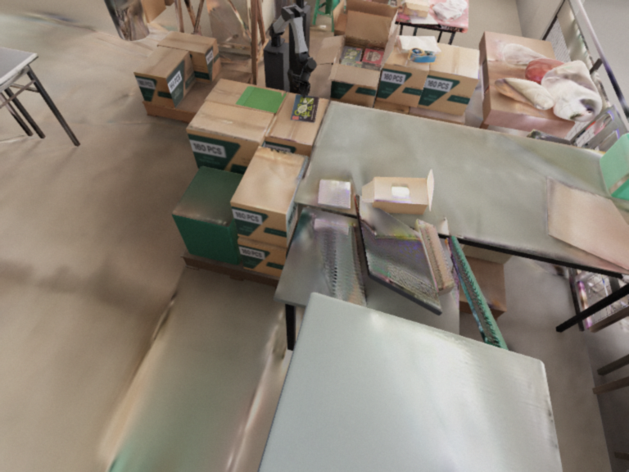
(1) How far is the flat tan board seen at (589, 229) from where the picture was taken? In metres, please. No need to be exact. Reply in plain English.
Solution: 1.7 meters.
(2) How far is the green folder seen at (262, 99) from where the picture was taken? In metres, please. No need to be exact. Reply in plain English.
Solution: 2.2 meters.
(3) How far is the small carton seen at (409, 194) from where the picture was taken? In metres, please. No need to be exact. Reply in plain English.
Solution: 1.7 meters.
